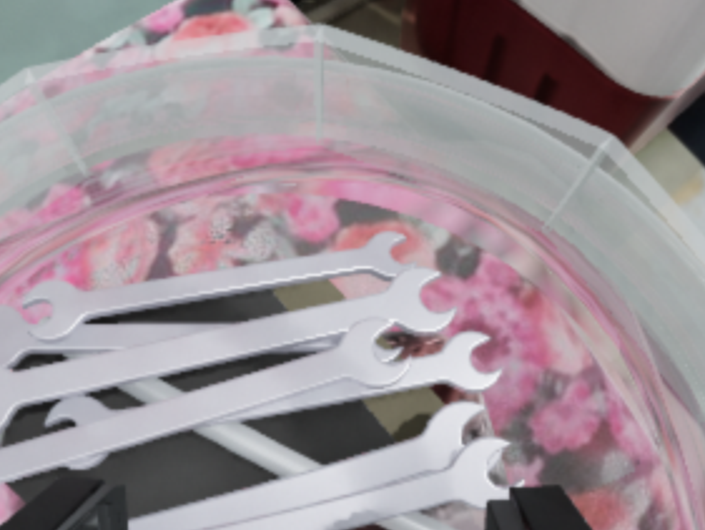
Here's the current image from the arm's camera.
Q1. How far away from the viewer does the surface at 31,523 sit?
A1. about 6.5 cm

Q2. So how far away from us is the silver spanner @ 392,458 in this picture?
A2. about 11.1 cm

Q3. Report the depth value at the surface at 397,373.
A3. about 11.7 cm

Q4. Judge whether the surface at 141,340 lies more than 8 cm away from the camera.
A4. yes

